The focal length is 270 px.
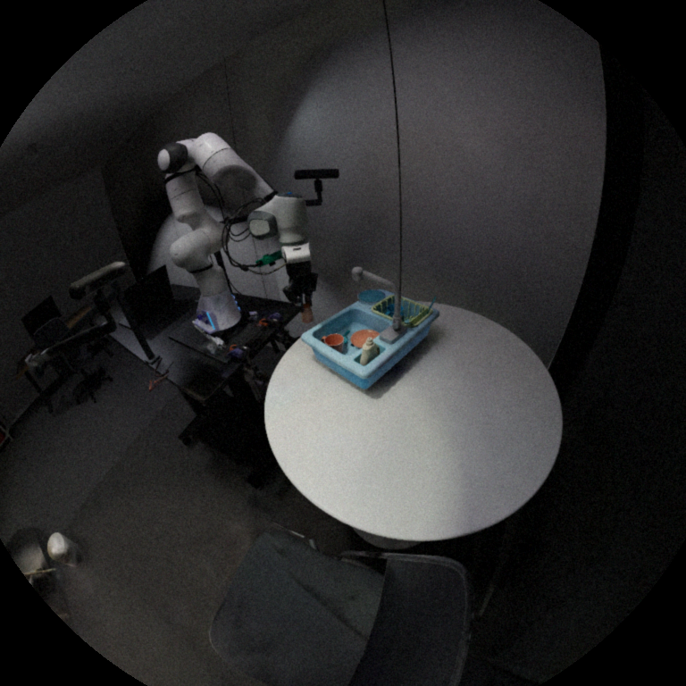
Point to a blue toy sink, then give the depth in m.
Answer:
(347, 321), 0.927 m

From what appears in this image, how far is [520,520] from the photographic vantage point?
3.662 ft

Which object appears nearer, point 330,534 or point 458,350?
point 458,350

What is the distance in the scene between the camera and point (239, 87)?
117.8 centimetres

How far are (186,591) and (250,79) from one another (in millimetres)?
3227

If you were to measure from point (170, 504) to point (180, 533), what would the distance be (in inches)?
9.95

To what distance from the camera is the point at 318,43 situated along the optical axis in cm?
80.8

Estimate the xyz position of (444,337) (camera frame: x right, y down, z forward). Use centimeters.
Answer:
(35.6, -2.0, 91.1)

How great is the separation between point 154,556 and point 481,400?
2076 mm

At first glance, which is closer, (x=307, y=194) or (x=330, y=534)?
(x=330, y=534)

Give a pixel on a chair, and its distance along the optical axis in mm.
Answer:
(340,606), 482 mm

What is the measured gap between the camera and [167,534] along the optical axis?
1.222 meters

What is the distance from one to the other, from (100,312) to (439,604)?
0.846m

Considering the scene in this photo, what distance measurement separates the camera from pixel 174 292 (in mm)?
1534

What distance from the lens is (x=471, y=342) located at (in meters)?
0.873

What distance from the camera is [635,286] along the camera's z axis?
2.034ft

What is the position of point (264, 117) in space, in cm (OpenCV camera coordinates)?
(-50.1, -144.6, 127.3)

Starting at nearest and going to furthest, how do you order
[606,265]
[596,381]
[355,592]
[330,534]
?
[355,592] → [606,265] → [596,381] → [330,534]

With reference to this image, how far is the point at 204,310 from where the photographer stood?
950 millimetres
